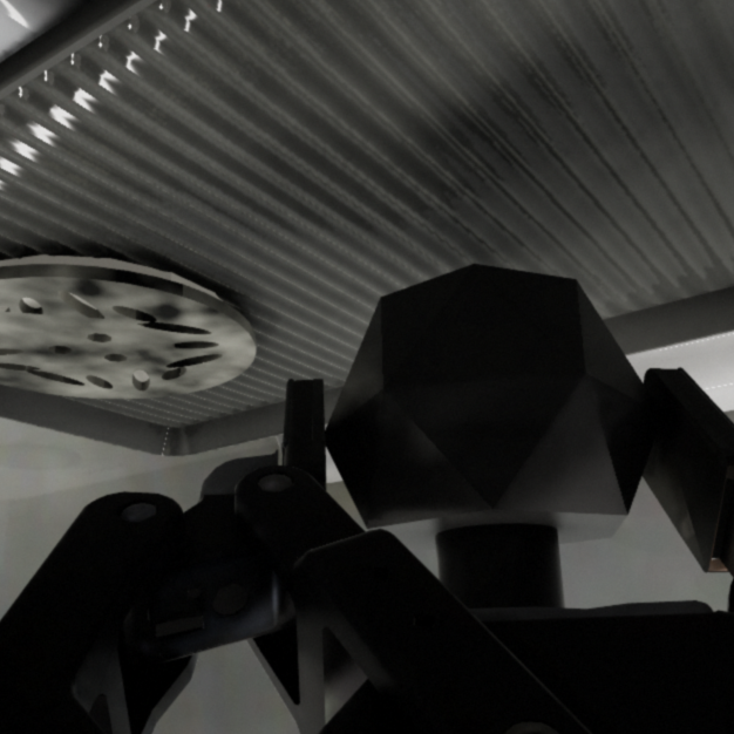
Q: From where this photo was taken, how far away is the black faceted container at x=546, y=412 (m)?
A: 0.13
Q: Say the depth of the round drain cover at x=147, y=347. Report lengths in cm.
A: 22
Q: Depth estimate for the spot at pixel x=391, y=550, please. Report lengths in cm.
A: 10
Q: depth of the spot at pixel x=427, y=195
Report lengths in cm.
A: 17
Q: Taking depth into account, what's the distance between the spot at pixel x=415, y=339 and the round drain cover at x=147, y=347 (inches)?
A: 4
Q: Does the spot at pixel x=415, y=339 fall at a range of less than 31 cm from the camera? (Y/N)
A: Y
